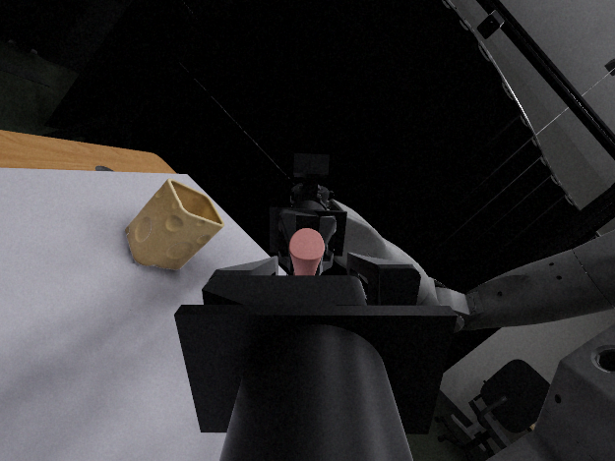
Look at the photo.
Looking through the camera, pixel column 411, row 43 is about 1.5 meters away.
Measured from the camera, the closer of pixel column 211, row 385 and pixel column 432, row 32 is pixel column 211, row 385.
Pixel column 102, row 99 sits 1.5 meters from the camera.
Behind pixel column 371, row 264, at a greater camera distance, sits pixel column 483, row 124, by 1.5 meters.
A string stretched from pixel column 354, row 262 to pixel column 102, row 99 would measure 2.0 meters.
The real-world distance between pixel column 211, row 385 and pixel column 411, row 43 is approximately 1.9 meters.
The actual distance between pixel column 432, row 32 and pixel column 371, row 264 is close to 1.9 meters.
